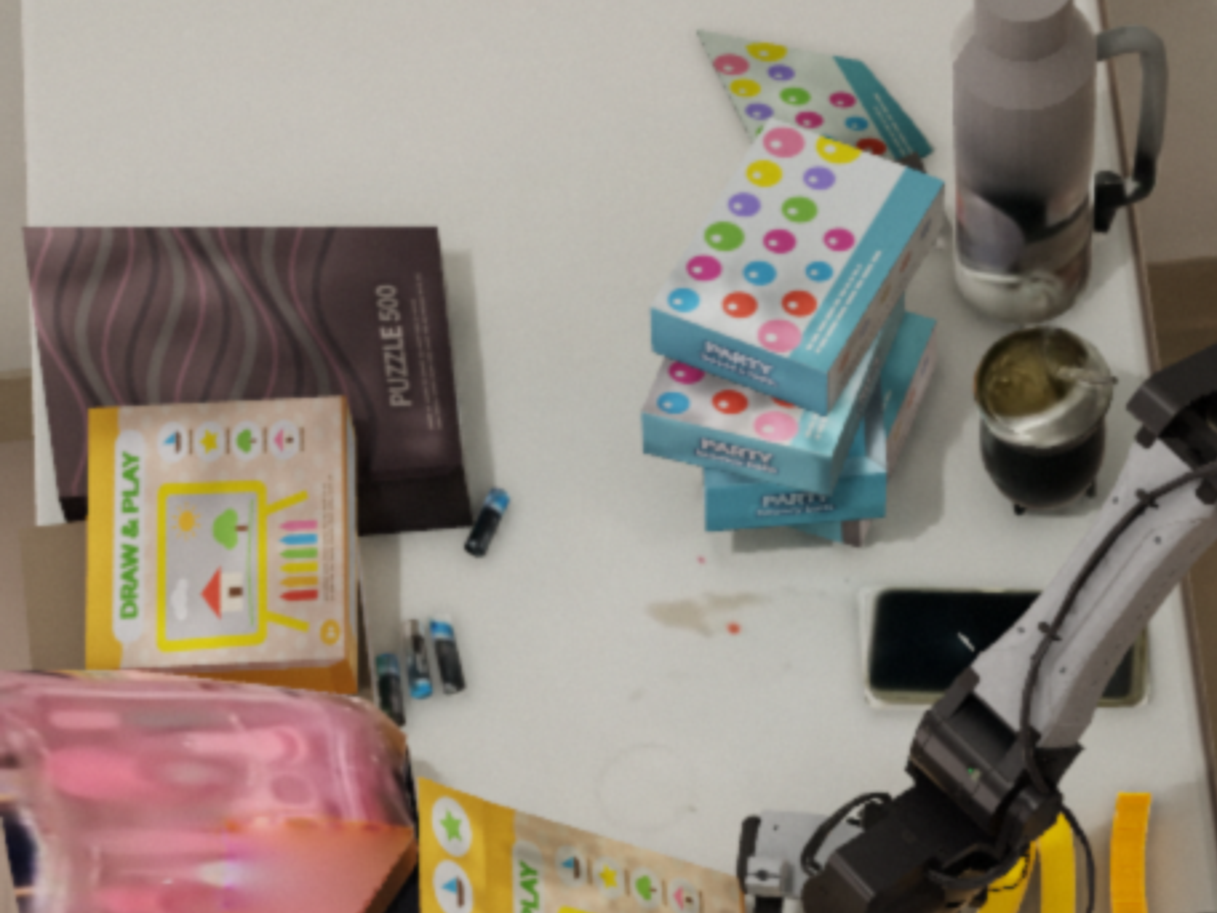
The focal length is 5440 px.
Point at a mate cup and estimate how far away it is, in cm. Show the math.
Pixel: (1039, 439)
Edges: (1043, 325), (1043, 509)
Apparent size = 509 - 325 = 184 px
Actual size ≈ 11.5 cm
Depth = focal length · actual size / apparent size = 5440 · 11.5 / 184 = 340.0 cm
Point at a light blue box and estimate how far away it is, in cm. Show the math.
Pixel: (812, 201)
Edges: (728, 378), (867, 152)
Apparent size = √((867 - 728)² + (378 - 152)²) = 265 px
Actual size ≈ 16.1 cm
Depth = focal length · actual size / apparent size = 5440 · 16.1 / 265 = 330.5 cm
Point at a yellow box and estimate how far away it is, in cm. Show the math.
Pixel: (268, 575)
Edges: (88, 544), (356, 544)
Apparent size = 356 - 88 = 268 px
Actual size ≈ 16.0 cm
Depth = focal length · actual size / apparent size = 5440 · 16.0 / 268 = 324.8 cm
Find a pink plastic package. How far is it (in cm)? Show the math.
Pixel: (212, 807)
Edges: (10, 870), (410, 870)
Apparent size = 410 - 10 = 400 px
Actual size ≈ 22.9 cm
Depth = focal length · actual size / apparent size = 5440 · 22.9 / 400 = 311.4 cm
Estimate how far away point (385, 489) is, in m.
3.336
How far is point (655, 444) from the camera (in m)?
3.267
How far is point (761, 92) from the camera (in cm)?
352.4
